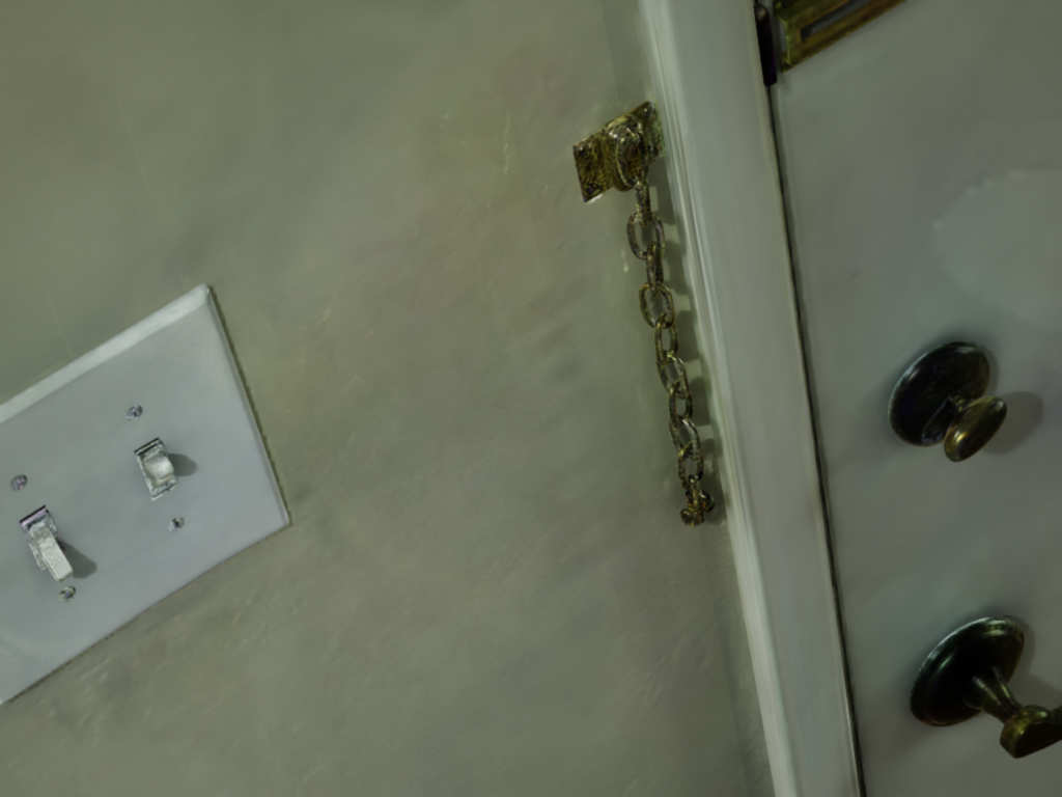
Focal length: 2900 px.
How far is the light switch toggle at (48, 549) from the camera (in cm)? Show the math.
Actual size ≈ 2.0 cm
Endpoints: (37, 529), (66, 580)
Apparent size = √((66 - 37)² + (580 - 529)²) = 59 px
Distance from the camera = focal length × actual size / apparent size = 2900 × 2.0 / 59 = 98.3 cm
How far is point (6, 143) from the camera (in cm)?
90.0
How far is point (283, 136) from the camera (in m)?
0.97
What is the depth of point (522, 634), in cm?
119.5
